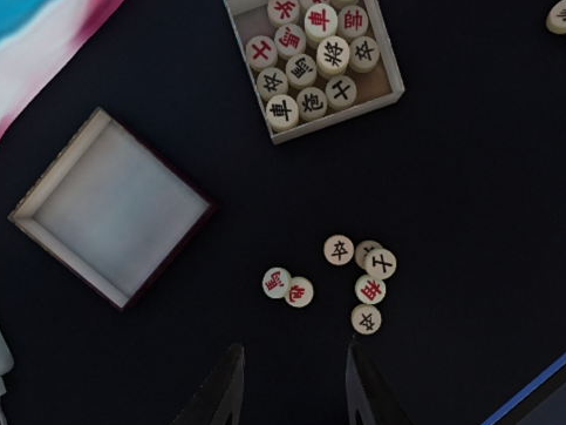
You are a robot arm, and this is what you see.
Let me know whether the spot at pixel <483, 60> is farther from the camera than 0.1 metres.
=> yes
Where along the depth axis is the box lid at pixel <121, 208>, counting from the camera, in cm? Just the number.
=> 26.1
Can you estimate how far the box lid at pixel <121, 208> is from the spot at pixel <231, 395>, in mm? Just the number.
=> 233
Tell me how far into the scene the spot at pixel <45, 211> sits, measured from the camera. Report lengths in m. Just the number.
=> 0.267
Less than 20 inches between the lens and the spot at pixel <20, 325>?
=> yes
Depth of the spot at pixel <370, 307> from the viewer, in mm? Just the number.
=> 233
